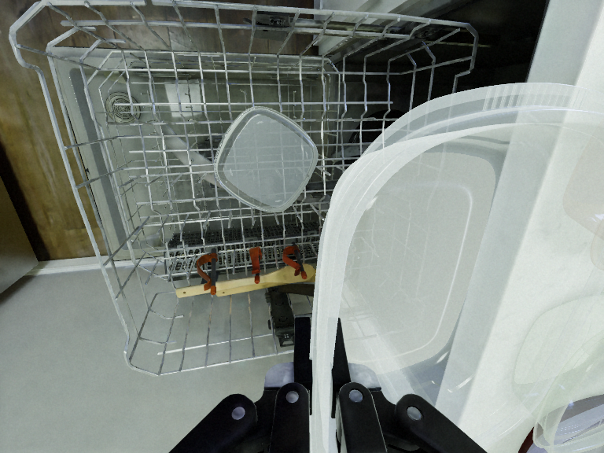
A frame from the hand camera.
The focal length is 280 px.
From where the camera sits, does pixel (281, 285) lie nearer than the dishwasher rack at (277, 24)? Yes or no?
no
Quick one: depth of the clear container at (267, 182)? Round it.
Somewhere near 45 cm.
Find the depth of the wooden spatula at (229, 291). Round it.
63 cm, roughly.
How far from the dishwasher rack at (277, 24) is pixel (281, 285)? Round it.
Somewhere around 50 cm.
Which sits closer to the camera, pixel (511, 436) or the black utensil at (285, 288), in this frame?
It looks like pixel (511, 436) is nearer.
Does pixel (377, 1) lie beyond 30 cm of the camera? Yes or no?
yes
